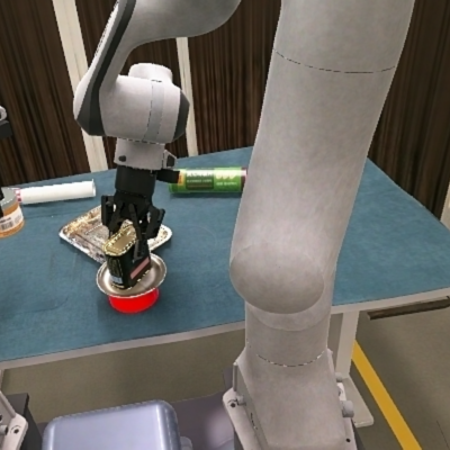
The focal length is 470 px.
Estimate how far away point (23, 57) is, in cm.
150.2
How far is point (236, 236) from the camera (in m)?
0.488
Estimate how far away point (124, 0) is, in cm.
57.8
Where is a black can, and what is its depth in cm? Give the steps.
Pixel: (119, 273)
Edges: (120, 228), (135, 285)
Size in pixels = √((135 − 120)² + (285 − 228)²) = 59 px
Real size ≈ 11.5 cm
Distance = focal length × real size / size in pixels = 470 × 11.5 / 59 = 91.6 cm
